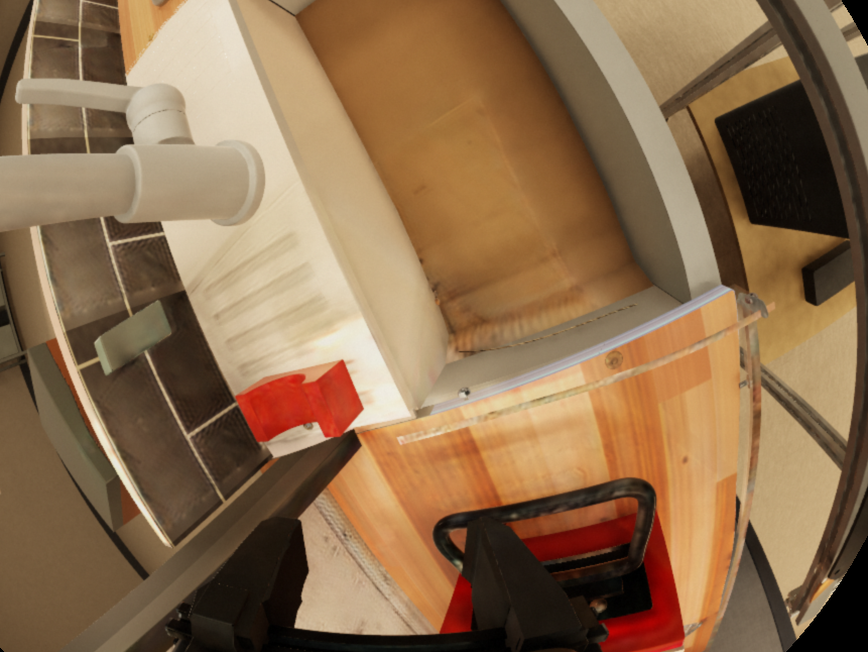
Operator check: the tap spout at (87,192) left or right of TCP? Left.
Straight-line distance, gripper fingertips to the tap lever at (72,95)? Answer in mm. 226 mm.
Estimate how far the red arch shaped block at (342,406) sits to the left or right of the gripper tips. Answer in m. Left 0.023 m.
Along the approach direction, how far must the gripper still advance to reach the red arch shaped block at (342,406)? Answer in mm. 79 mm.
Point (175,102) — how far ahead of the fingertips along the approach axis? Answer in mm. 56 mm.
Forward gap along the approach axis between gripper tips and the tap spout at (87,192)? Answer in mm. 8 mm.
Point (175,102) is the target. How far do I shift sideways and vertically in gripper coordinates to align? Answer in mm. Left 107 mm / up 171 mm.
